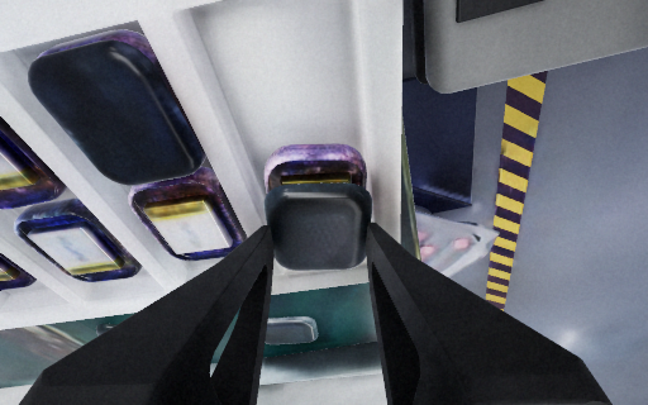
How far from the point at 376,282 is the black cover @ 332,215? [millimetres] Digits only.
27
Do you think the point at 537,404 or the black cover @ 332,215 is closer to the camera?
point at 537,404
Where along the depth axis is the point at 163,99, counting from the camera? [millimetres] Digits only.
94
The point at 336,260 and the point at 376,282: which of them is farther from the lens?
point at 336,260
